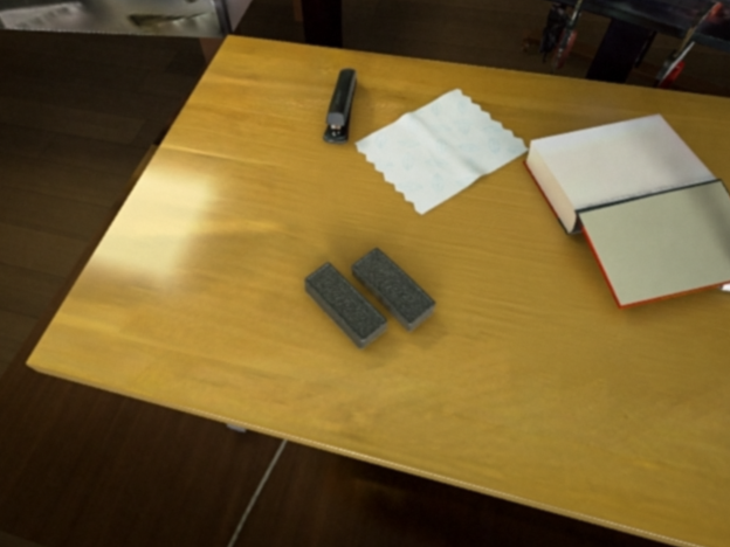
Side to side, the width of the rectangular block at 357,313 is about 2 in.
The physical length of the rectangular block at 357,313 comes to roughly 5 in.
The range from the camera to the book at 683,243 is 27 in.
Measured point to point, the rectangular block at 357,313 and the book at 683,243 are 19 in apart.
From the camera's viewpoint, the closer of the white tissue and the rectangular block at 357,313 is the rectangular block.
